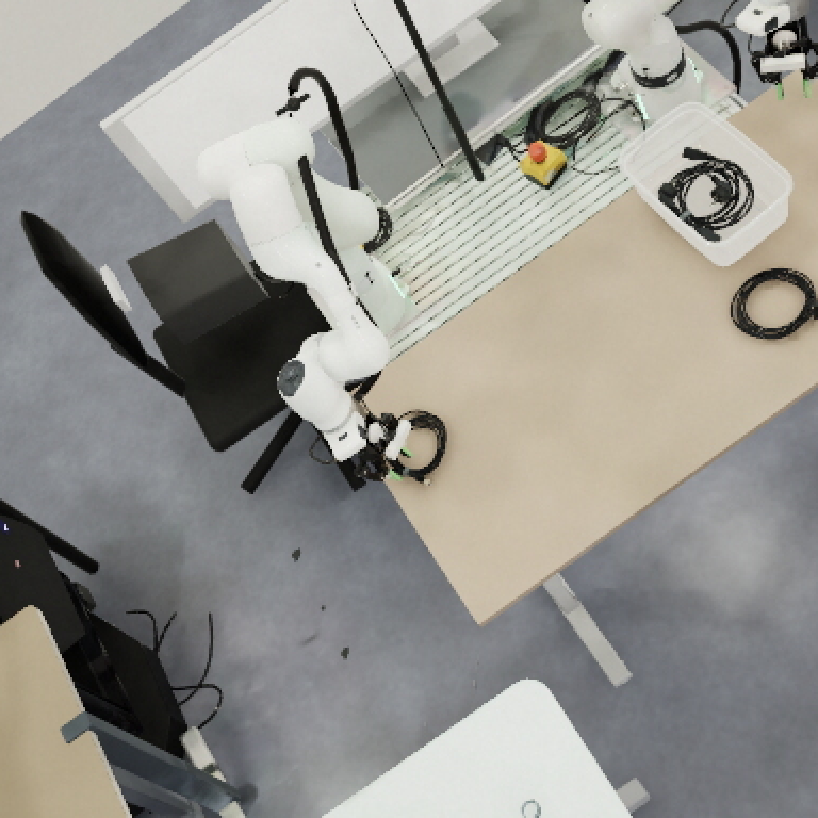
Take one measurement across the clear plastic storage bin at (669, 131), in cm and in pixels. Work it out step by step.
Actual span ≈ 33.0 cm
Edges: (654, 123), (766, 236)
Span in the image = √((766 - 654)² + (236 - 123)²) = 159 px
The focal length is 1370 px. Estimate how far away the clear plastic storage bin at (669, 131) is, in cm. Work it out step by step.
Depth = focal length × actual span / span in the image = 1370 × 33.0 / 159 = 284.3 cm
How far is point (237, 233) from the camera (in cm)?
441.9
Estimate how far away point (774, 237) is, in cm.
270.3
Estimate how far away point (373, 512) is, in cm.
376.8
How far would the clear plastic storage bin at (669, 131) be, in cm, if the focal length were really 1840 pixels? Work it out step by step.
Depth = focal length × actual span / span in the image = 1840 × 33.0 / 159 = 381.9 cm
